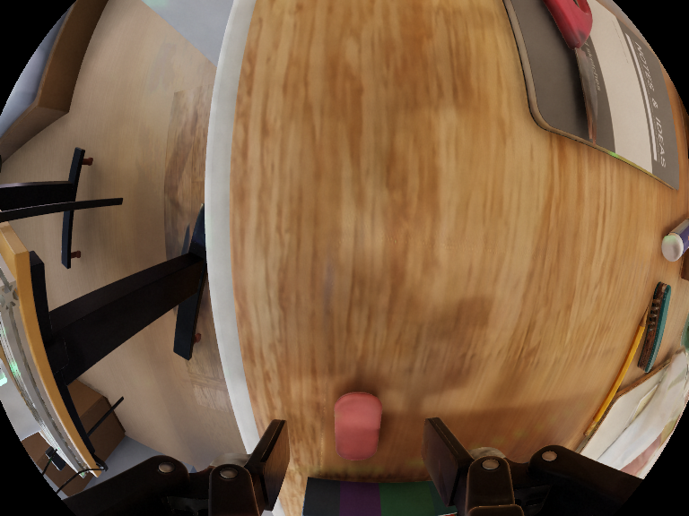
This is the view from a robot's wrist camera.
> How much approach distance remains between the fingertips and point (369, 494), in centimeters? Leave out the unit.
3.2
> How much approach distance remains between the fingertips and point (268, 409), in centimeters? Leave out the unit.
1.9
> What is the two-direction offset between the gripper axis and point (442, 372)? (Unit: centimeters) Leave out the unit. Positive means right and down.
(4.1, -2.7)
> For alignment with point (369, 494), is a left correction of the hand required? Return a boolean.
False
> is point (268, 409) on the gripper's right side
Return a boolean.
False
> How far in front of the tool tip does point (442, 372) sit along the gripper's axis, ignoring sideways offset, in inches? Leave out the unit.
0.3
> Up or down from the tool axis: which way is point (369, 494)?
down
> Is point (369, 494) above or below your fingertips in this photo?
Below
